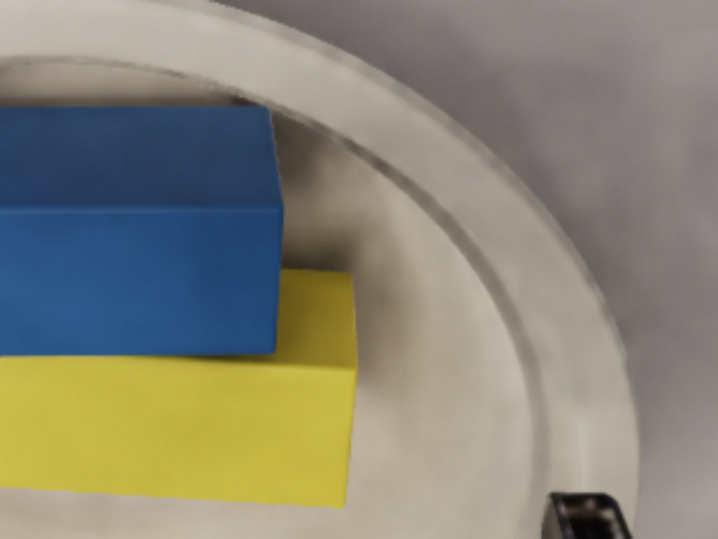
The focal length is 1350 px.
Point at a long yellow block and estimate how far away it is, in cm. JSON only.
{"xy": [286, 449], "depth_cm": 21.5}
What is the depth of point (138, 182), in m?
0.198
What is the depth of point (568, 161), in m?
0.227
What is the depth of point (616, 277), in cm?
23.8
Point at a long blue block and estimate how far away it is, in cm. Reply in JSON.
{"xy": [82, 263], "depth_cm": 19.8}
